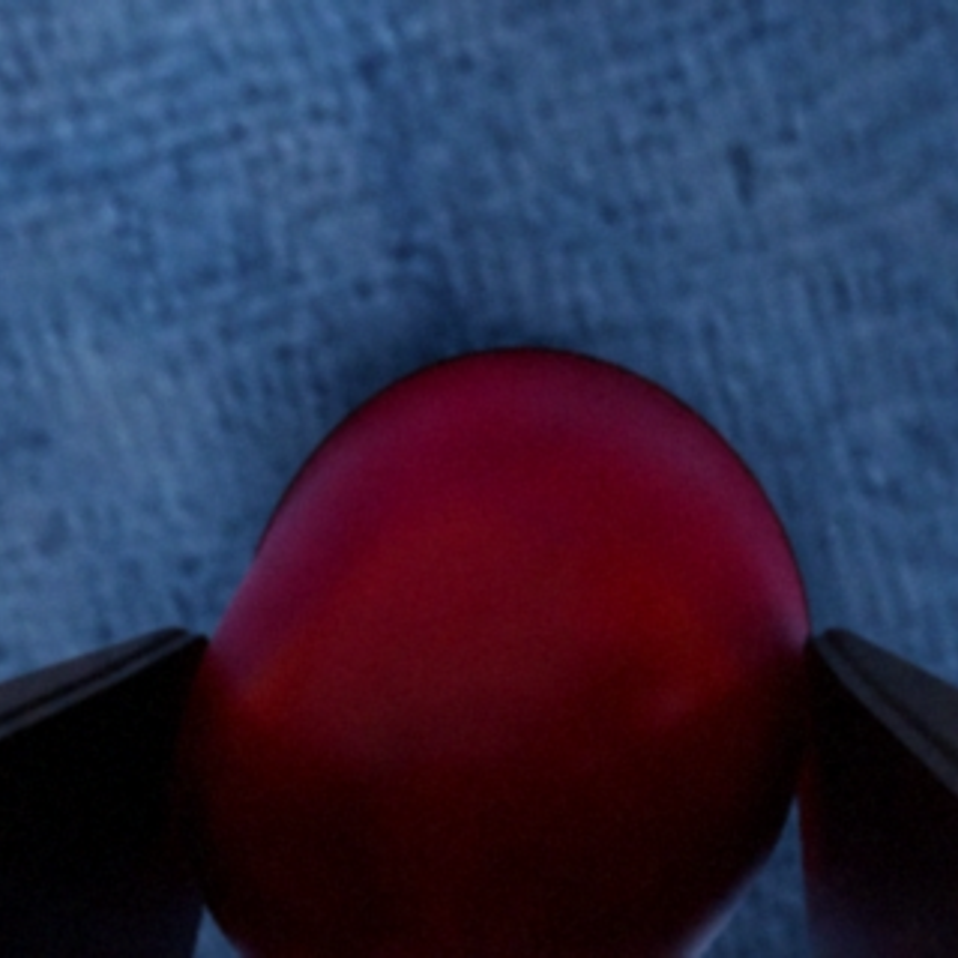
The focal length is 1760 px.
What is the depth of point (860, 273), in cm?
12.0
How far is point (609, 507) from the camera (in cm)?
9.4
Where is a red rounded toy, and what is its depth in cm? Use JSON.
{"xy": [480, 645], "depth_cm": 8.3}
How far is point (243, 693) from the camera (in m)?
0.089
